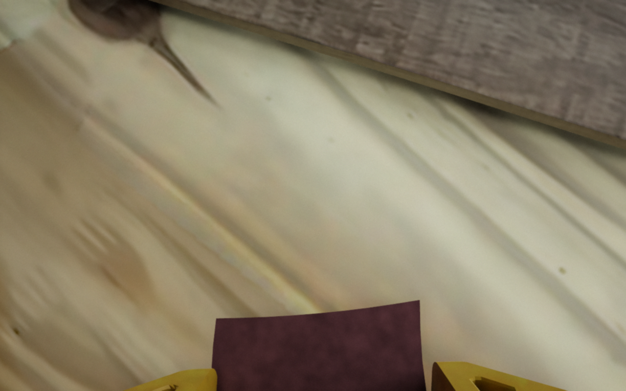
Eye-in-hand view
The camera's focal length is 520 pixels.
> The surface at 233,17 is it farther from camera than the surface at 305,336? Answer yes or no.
Yes.
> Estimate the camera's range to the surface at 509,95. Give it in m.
0.150 m.
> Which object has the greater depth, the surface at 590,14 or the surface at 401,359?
The surface at 590,14.
